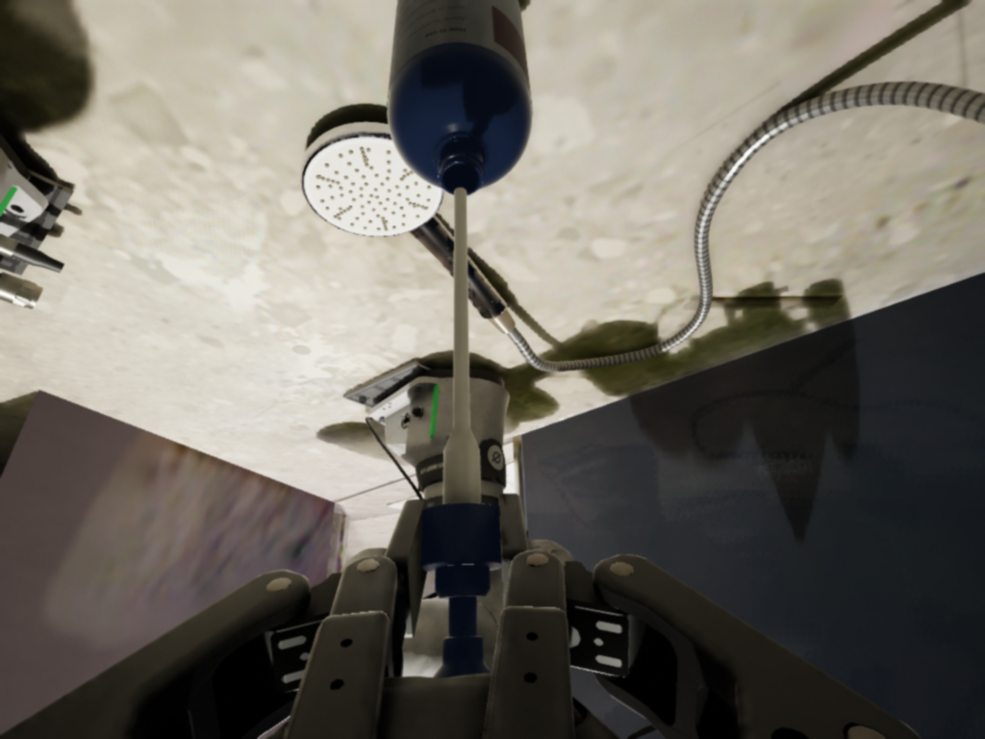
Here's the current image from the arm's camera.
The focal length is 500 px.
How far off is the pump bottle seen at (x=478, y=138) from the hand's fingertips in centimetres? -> That's about 16.9cm.
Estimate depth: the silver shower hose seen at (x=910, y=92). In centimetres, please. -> Its depth is about 31.1cm.
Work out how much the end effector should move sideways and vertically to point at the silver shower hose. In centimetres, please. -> That's 27.3cm to the right and 19.5cm up.
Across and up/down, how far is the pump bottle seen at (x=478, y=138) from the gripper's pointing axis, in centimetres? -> It's 0.4cm to the right and 14.2cm up in the gripper's frame.
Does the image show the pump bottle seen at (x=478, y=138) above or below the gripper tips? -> In the image, the pump bottle seen at (x=478, y=138) is above the gripper tips.
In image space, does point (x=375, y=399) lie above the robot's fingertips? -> Yes.
